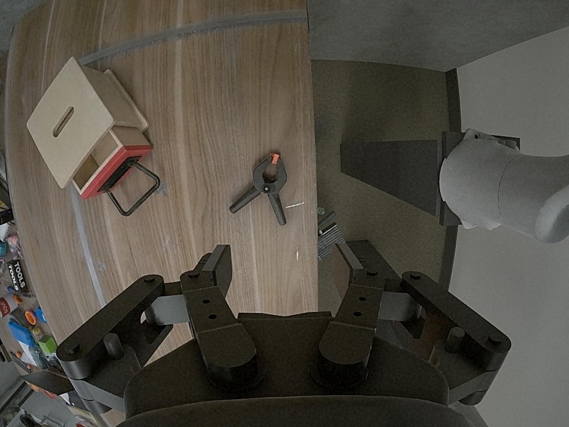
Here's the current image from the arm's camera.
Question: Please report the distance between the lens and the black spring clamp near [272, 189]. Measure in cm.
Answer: 41.5 cm

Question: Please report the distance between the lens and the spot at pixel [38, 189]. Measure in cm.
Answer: 43.6 cm

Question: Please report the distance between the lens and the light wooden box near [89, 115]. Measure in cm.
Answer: 30.2 cm

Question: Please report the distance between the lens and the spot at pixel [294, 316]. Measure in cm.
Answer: 8.6 cm

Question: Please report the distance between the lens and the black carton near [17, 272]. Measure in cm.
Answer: 59.0 cm

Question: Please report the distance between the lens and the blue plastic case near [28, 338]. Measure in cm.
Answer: 60.5 cm

